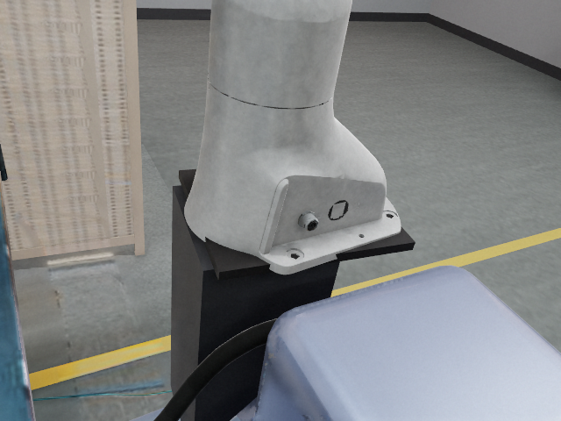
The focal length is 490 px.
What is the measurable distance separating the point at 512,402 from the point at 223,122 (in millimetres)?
293

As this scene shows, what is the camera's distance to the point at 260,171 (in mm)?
408

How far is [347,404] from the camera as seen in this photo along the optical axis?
30.8cm

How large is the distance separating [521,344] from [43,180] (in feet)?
4.020

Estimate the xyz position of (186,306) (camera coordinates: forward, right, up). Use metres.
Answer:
(0.534, -0.102, -0.104)

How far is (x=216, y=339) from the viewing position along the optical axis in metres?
0.493

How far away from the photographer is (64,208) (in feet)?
4.430

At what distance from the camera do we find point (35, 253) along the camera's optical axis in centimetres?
139.4

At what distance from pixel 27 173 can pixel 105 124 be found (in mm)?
233

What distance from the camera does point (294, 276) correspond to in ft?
1.577

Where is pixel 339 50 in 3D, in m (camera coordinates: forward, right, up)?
(0.389, 0.047, 0.127)

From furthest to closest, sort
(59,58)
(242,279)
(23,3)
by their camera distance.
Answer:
1. (59,58)
2. (23,3)
3. (242,279)

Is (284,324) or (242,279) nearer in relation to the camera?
(284,324)

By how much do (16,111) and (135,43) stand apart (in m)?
0.323

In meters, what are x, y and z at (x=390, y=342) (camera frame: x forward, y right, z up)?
(0.351, 0.078, -0.094)

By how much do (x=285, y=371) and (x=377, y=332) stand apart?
0.072m

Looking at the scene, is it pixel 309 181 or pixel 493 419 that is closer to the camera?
pixel 493 419

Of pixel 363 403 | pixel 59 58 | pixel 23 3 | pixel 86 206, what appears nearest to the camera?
pixel 363 403

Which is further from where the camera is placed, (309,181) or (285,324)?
(309,181)

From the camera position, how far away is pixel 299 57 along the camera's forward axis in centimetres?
36.4

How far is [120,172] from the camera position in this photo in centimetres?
135.2

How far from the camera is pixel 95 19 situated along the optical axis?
111.1 cm

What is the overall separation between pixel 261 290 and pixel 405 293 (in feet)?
0.470
